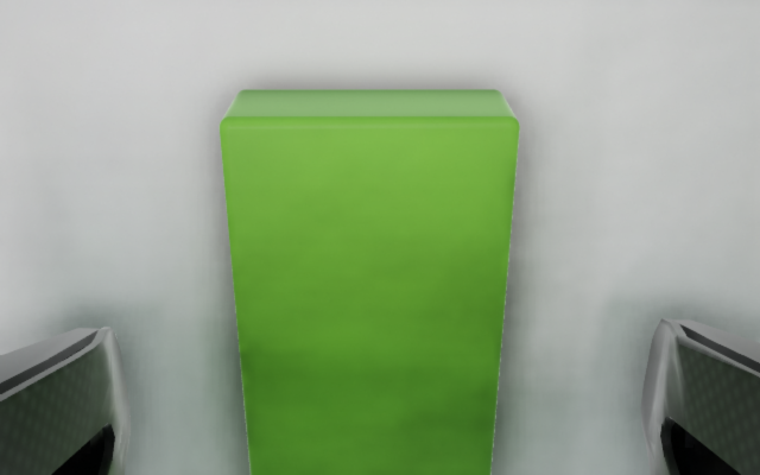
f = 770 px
left or right from the gripper to pixel (743, 31) = Right
left or right from the gripper to pixel (753, 183) = Right
left or right from the gripper to pixel (558, 163) = Right
EE vertical move in image to aim at pixel (558, 163) = Up
forward fingertip travel left to pixel (753, 183) = 1.6cm
pixel (558, 163) forward offset from the fingertips along the approach axis = 1.5cm
